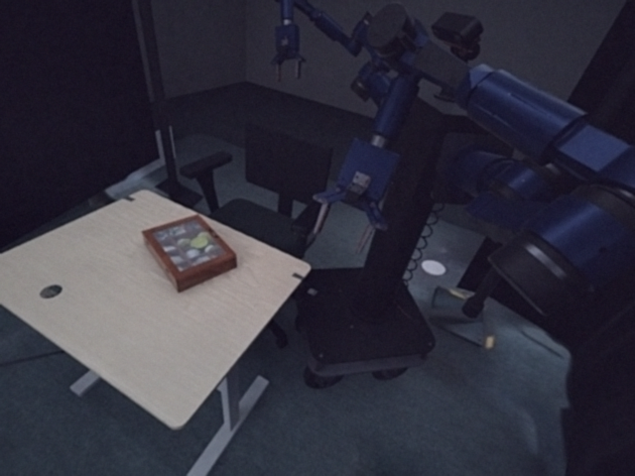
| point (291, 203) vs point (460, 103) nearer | point (460, 103) |
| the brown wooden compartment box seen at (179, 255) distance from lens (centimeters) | 96.5 |
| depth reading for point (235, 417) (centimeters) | 122.2 |
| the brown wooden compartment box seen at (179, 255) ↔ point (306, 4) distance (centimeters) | 105.9 |
